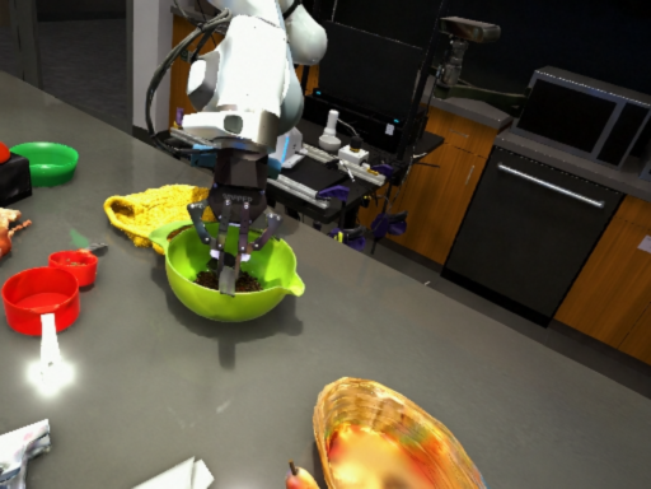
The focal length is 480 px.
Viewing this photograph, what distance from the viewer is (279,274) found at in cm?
76.6

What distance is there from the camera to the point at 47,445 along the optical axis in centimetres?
49.1

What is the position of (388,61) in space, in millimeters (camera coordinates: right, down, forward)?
(216, -627, 1647)

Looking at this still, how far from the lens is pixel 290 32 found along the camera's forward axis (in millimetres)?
1135

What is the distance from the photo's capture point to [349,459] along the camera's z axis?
1.822 feet

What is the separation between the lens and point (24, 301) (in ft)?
2.15

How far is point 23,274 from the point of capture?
0.64 meters

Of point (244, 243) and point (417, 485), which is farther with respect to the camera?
point (244, 243)

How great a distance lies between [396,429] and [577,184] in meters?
1.94

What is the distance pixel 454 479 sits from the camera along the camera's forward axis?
53.3 cm

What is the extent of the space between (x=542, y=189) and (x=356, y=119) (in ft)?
3.37

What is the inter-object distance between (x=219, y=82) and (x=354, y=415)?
1.556 feet

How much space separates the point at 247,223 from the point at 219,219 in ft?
0.13

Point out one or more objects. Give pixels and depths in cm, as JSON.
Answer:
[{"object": "red measuring cup", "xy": [36, 288], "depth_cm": 66.4}]

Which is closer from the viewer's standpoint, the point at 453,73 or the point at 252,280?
the point at 252,280

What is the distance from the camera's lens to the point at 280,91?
65.6cm

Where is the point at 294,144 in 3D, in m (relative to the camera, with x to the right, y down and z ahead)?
(-0.091, -0.292, 1.401)

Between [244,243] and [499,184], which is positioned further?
[499,184]
